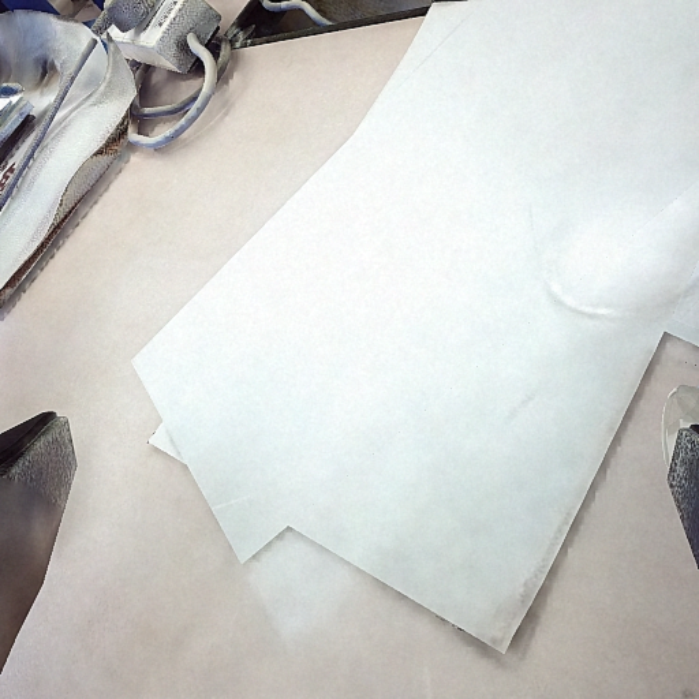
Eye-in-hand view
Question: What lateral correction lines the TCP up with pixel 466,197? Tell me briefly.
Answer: Maybe 2 inches to the right.

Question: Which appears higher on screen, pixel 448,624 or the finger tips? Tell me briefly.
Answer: The finger tips are higher in the image.

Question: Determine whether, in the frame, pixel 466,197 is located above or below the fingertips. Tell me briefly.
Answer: In the frame, pixel 466,197 is above the fingertips.

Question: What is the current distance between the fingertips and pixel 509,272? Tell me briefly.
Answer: Roughly 8 inches.

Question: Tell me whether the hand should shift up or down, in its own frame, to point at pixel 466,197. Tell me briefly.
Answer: You'd move down.

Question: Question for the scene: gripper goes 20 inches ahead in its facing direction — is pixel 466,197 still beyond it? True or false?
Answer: False.

